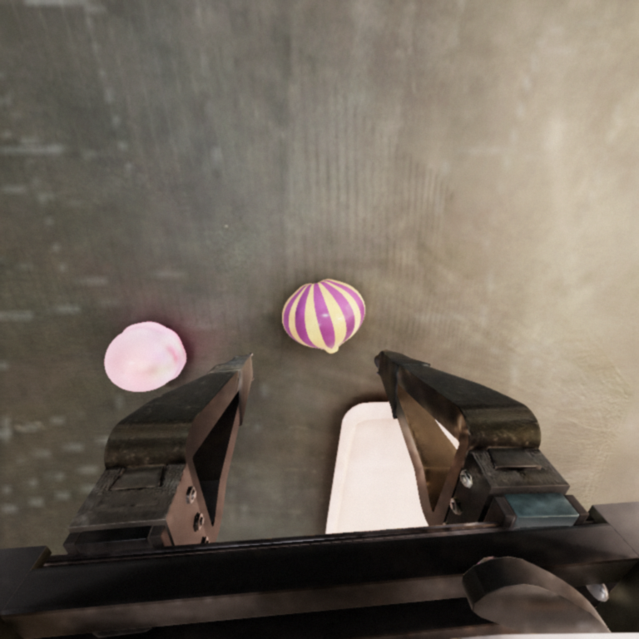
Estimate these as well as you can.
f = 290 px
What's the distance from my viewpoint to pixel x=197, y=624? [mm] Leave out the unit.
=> 65
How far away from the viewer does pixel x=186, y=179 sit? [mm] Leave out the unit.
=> 171
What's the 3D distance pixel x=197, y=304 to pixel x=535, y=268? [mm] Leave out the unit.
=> 233
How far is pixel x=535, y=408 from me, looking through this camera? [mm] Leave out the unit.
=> 227
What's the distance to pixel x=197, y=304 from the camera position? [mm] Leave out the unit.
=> 191
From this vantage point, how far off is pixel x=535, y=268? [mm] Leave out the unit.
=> 197
